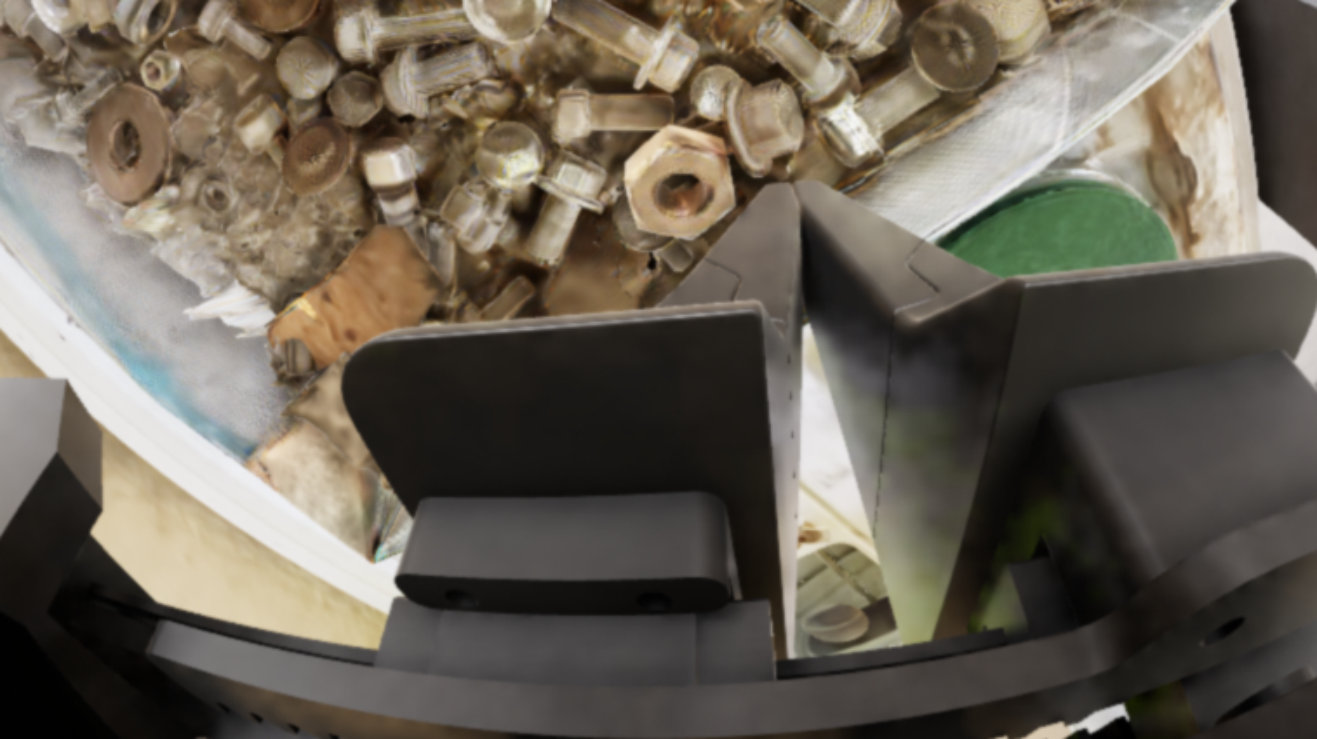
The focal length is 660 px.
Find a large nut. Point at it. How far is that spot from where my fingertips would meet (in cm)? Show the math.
Where the fingertips would meet: pixel (791, 213), depth: about 11.1 cm
Large nut: pixel (708, 209), depth: about 12.5 cm
Forward = object depth - fingertip depth = 12.5 - 11.1 = 1.4 cm
Right of the fingertips: about -1.5 cm
Down from the fingertips: about -0.2 cm
Distance = sqrt(forward^2 + right^2 + down^2) = sqrt(1.4^2 + (-1.5)^2 + (-0.2)^2) = 2.1 cm
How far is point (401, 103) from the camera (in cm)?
11.6
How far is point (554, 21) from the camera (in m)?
0.113
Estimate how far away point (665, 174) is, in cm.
11.8
